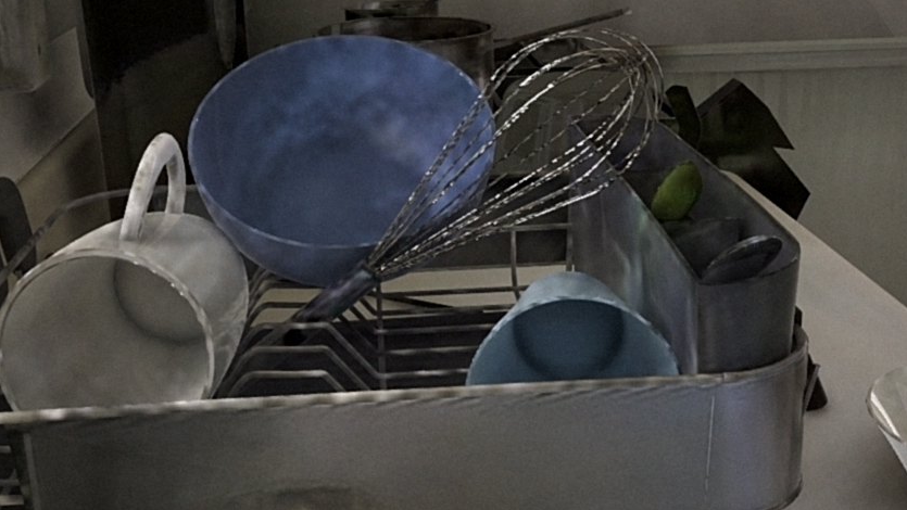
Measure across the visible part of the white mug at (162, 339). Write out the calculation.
Real size ≈ 8.8 cm
Edge pixels: (65, 247), (216, 390)
Size in pixels = sqrt((216 - 65)^2 + (390 - 247)^2) = 208 px
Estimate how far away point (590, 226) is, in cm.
67.5
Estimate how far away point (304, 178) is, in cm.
72.5
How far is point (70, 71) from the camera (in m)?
1.087
